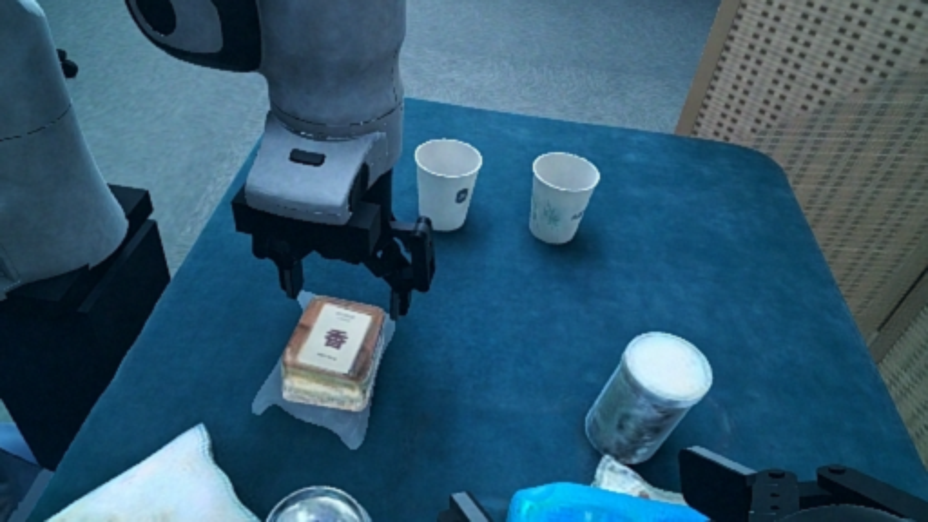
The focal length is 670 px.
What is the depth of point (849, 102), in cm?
107.4
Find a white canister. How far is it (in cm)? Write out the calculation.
Location: (613, 423)
Endpoints: (596, 400), (663, 440)
Size in the image = √((663 - 596)² + (440 - 400)²) = 78 px
True size ≈ 6.0 cm
Depth = focal length · true size / size in the image = 670 · 6.0 / 78 = 51.5 cm
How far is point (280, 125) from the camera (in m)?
0.426
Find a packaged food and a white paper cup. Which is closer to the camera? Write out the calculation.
Packaged food: at (325, 379), depth ≈ 55.7 cm
White paper cup: at (455, 180), depth ≈ 70.2 cm
Compare the depths: 55.7 < 70.2
Answer: packaged food
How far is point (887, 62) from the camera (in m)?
1.013
